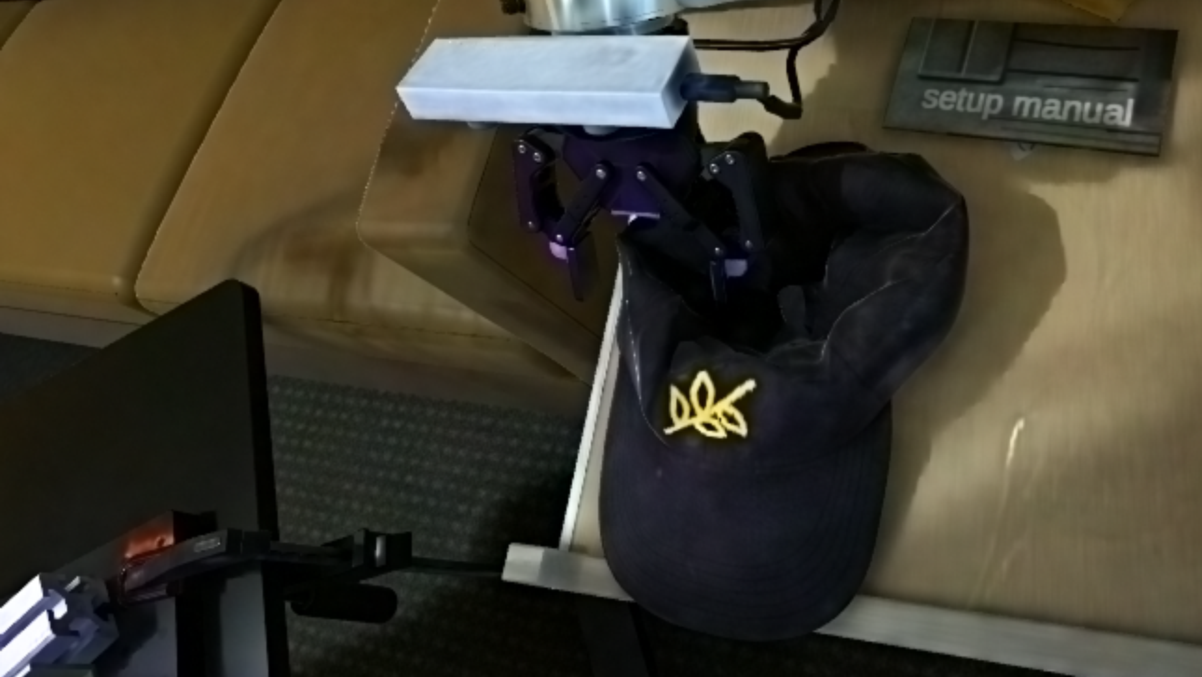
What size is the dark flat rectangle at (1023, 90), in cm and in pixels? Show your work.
Real size ≈ 15.2 cm
Opposite edges: (892, 84), (1168, 98)
Apparent size = √((1168 − 892)² + (98 − 84)²) = 276 px
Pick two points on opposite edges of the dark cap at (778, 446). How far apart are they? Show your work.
Real size ≈ 24.7 cm
Opposite edges: (766, 641), (798, 149)
Apparent size = √((798 − 766)² + (641 − 149)²) = 493 px
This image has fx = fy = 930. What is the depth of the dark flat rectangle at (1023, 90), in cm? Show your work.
Depth = focal length × real size / apparent size = 930 × 15.2 / 276 = 51.2 cm
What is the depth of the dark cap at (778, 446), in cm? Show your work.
Depth = focal length × real size / apparent size = 930 × 24.7 / 493 = 46.6 cm
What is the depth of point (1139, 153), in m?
0.499
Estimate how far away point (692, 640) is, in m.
1.151
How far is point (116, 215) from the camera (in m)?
1.187
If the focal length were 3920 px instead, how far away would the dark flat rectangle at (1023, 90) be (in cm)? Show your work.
Depth = focal length × real size / apparent size = 3920 × 15.2 / 276 = 215.9 cm
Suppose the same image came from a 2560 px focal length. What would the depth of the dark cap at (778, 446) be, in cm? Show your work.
Depth = focal length × real size / apparent size = 2560 × 24.7 / 493 = 128.3 cm
